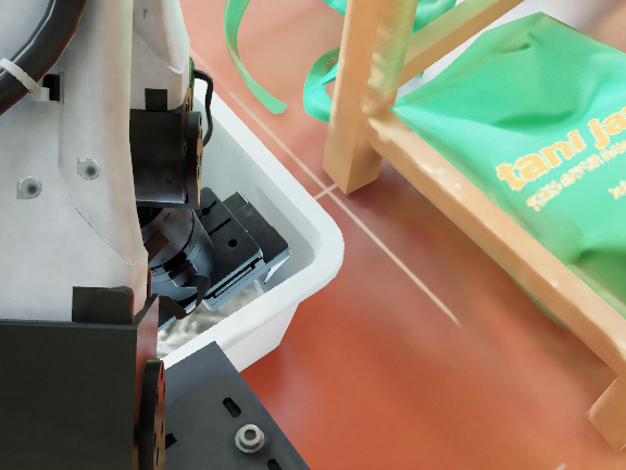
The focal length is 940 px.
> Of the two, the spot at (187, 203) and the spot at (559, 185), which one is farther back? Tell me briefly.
Looks like the spot at (559, 185).
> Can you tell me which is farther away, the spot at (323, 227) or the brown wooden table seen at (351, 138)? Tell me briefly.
My answer is the brown wooden table seen at (351, 138).
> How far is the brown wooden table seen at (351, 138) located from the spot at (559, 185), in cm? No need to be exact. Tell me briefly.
That's roughly 17cm.
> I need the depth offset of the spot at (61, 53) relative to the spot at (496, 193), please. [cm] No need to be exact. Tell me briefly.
I'd say -48cm.
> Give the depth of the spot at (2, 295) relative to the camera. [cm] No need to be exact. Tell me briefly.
It's 28cm away.
